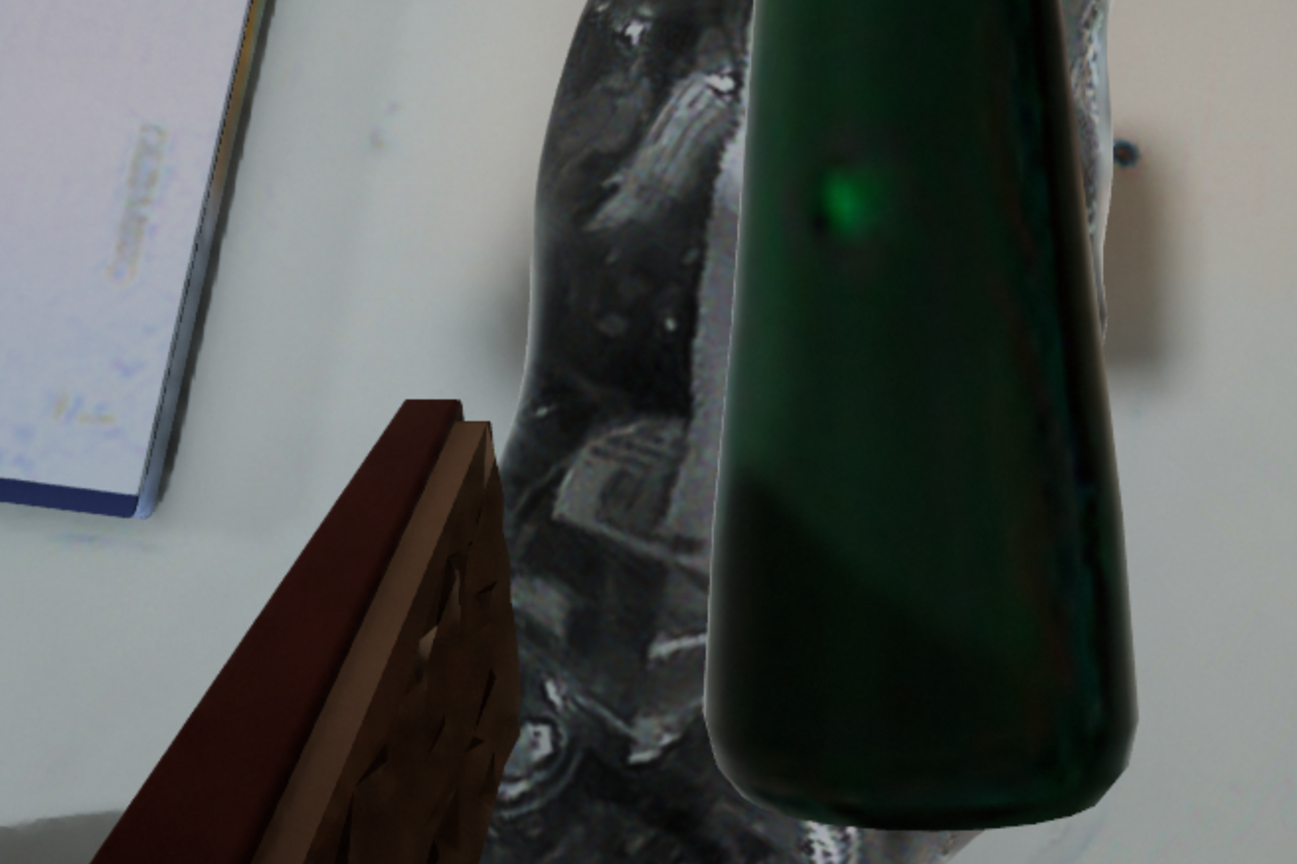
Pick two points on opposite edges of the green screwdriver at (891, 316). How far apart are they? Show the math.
Real span ≈ 2.6 cm
Endpoints: (731, 316), (1098, 316)
Apparent span = 1098 − 731 = 367 px
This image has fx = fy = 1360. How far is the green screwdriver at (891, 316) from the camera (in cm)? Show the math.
Distance from the camera = focal length × real span / apparent span = 1360 × 2.6 / 367 = 9.6 cm
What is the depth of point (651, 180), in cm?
27.6
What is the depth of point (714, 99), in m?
0.28
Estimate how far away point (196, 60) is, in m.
0.33
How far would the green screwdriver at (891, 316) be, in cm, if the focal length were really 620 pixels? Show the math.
Distance from the camera = focal length × real span / apparent span = 620 × 2.6 / 367 = 4.4 cm
